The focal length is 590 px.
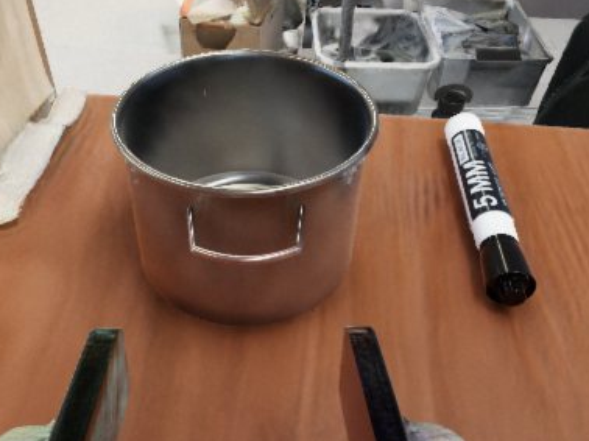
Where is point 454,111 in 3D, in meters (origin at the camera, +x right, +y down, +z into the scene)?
(0.371, -0.256, 1.405)

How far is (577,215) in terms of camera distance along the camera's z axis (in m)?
0.282

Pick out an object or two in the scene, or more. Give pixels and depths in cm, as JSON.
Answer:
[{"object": "silver metal pot", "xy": [281, 211], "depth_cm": 18.5}]

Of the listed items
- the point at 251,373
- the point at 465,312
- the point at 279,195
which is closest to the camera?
the point at 279,195

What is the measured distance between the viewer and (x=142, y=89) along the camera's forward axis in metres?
0.223

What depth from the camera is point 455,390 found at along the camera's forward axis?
20.8 cm

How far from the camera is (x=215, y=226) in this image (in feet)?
0.614

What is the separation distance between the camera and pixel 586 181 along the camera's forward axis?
30.3cm

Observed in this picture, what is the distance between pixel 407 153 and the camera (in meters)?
0.313

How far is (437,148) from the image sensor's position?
0.318 metres

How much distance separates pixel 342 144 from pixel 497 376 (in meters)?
0.106

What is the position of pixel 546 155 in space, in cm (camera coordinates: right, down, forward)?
(13.1, -3.4, 31.8)

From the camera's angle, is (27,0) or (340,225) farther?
(27,0)

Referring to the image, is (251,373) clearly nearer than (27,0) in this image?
Yes

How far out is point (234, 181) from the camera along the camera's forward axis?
285mm

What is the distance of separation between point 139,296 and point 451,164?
0.172 meters

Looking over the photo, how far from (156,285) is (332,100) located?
0.103 meters

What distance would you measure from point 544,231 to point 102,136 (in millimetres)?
225
